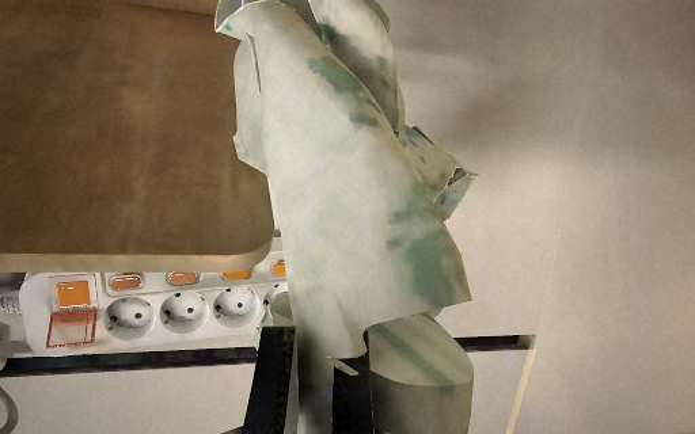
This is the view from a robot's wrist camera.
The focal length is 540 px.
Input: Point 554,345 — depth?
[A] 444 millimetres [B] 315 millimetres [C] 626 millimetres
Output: C
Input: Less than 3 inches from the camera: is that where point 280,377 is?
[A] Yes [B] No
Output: B
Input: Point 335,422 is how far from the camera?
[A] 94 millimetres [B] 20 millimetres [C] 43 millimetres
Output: A
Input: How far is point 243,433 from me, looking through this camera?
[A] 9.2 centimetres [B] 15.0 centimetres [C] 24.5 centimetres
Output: A
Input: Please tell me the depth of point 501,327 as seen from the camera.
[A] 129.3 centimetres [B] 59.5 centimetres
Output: B
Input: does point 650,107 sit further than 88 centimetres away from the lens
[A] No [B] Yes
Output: A
